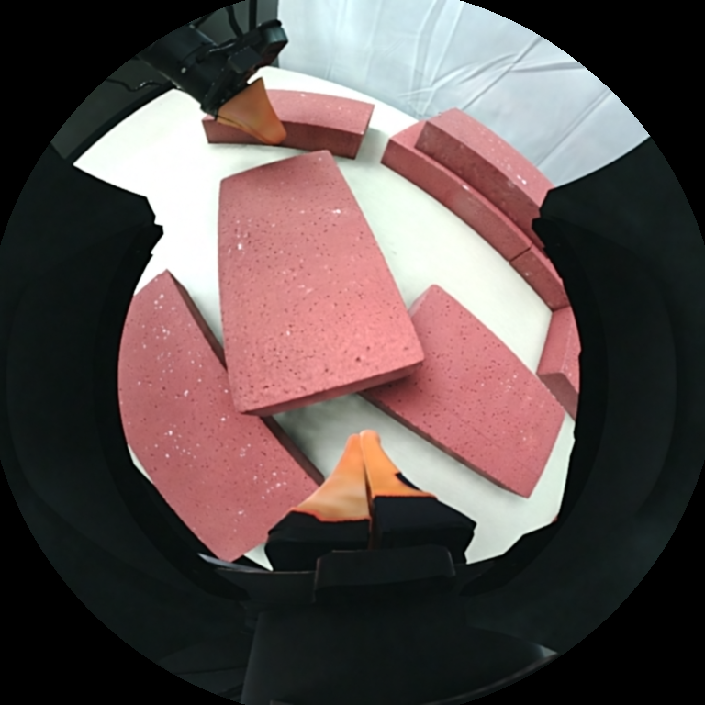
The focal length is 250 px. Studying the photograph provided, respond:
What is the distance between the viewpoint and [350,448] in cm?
9.9

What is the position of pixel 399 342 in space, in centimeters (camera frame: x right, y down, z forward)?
(2.9, -0.6, 15.2)

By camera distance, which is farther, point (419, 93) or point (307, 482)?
point (419, 93)

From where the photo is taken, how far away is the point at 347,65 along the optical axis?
299 millimetres

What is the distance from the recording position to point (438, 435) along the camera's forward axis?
0.197 metres

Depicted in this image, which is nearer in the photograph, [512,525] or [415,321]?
[415,321]

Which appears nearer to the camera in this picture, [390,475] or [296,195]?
[390,475]

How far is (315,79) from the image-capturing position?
324 mm

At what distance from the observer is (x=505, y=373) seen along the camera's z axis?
0.719 ft

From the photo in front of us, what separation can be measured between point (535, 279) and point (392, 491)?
372 millimetres

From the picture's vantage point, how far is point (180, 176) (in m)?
0.238

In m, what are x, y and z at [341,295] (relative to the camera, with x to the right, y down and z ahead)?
(-0.007, -0.037, 0.159)

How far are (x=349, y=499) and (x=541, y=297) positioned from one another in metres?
0.404

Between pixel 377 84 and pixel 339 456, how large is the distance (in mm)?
685

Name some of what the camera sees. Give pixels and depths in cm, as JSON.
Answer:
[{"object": "red brick", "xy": [289, 260], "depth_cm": 16.6}]

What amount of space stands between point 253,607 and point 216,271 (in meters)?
0.274

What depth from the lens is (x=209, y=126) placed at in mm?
219

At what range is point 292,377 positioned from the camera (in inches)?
5.69
